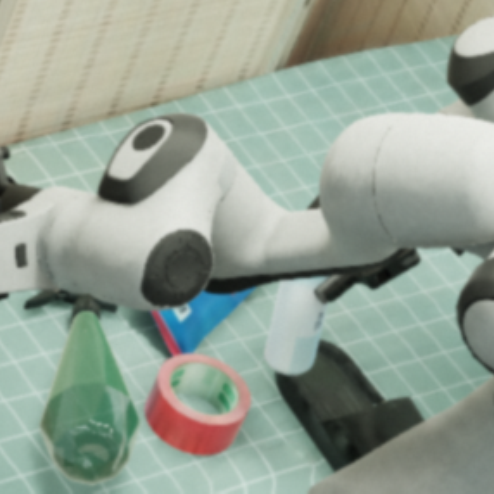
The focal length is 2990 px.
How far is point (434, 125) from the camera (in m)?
2.40
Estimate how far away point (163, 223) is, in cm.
251.4
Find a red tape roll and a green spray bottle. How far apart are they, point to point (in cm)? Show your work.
Red tape roll: at (180, 425), depth ≈ 305.8 cm
Green spray bottle: at (78, 394), depth ≈ 294.9 cm
Offset across the image ≈ 10.2 cm
Depth offset = 305.8 − 294.9 = 10.9 cm
Total distance = √(offset across the image² + depth offset²) = √(10.2² + 10.9²) = 14.9 cm
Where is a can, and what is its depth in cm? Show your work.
Location: (304, 323)
Opposite edges: (271, 317), (320, 329)
Apparent size = √((320 − 271)² + (329 − 317)²) = 50 px
Physical size ≈ 5.1 cm
Depth = focal length × physical size ÷ apparent size = 2990 × 5.1 ÷ 50 = 305.0 cm
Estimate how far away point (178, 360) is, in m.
3.11
